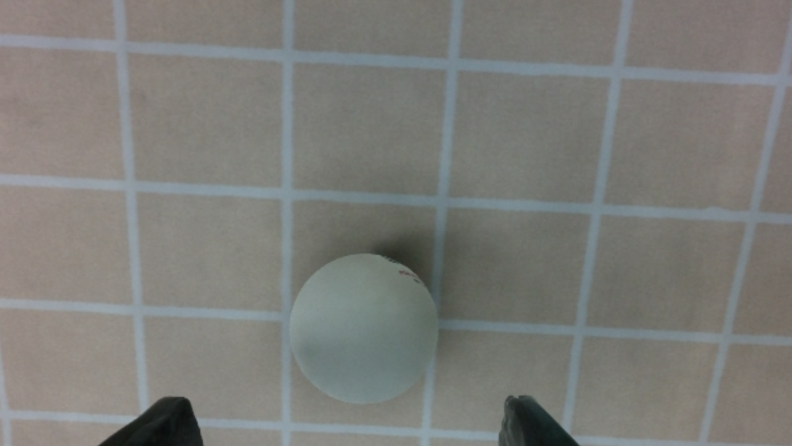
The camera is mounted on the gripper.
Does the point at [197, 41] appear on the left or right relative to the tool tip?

left

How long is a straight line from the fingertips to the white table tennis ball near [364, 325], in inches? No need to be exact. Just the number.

1

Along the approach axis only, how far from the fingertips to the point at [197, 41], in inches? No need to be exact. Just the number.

3

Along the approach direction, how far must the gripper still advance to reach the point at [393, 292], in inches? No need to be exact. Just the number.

1

